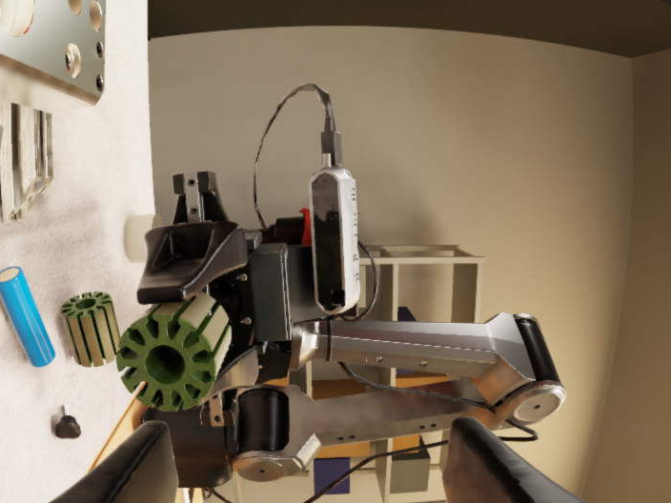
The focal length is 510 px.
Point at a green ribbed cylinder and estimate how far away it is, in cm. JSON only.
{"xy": [186, 352], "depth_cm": 18.6}
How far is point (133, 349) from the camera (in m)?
0.19
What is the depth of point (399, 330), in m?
0.43
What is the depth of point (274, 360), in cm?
39.7
